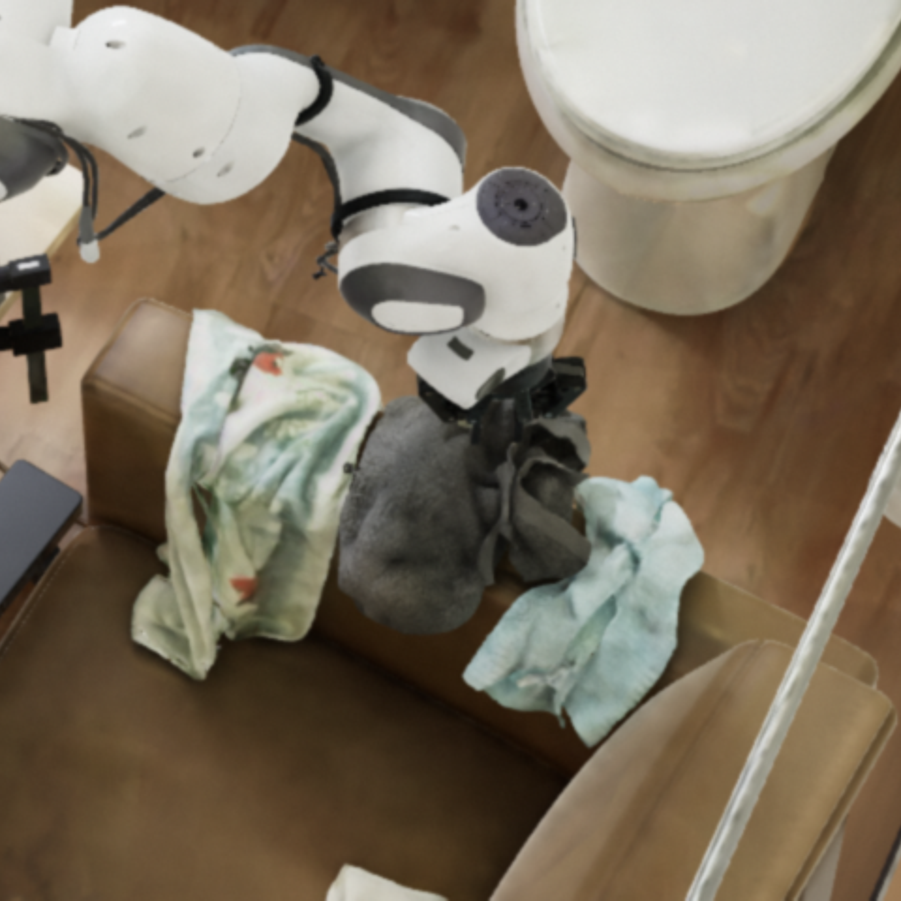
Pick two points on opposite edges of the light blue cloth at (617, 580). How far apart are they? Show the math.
True size ≈ 21.3 cm
Endpoints: (540, 711), (671, 491)
Size in the image = √((671 − 540)² + (711 − 491)²) = 256 px
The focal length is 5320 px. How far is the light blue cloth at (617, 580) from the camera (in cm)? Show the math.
Distance from the camera = focal length × true size / size in the image = 5320 × 21.3 / 256 = 442.6 cm
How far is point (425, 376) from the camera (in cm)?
412.6
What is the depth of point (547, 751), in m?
4.613
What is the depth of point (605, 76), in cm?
492.4
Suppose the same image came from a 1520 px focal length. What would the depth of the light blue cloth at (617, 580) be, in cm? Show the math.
Distance from the camera = focal length × true size / size in the image = 1520 × 21.3 / 256 = 126.5 cm
